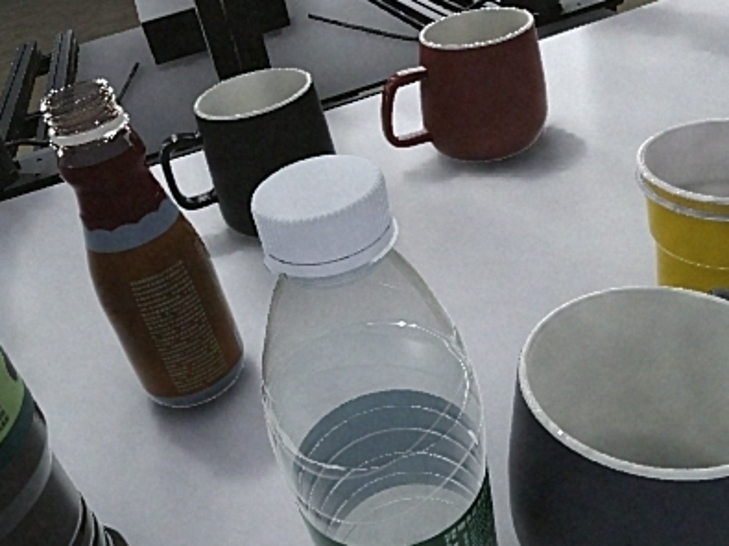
Measured from the camera, the clear water bottle @ [406, 489] is 175mm away.
Measured from the camera, the yellow cup @ [726, 179] is 333mm away.
Measured from the camera, the black mug @ [281, 130] is 445mm away.
Measured from the camera, the red cup @ [475, 98] is 480mm away.
Measured from the camera, the brown drink bottle @ [179, 288] is 326mm away.
Measured from the camera, the spot at [454, 176] is 510mm away.
The camera is separated from the spot at [45, 318] by 460mm.
Straight-line distance, the black mug @ [281, 130] to the yellow cup @ [726, 179]: 253mm.
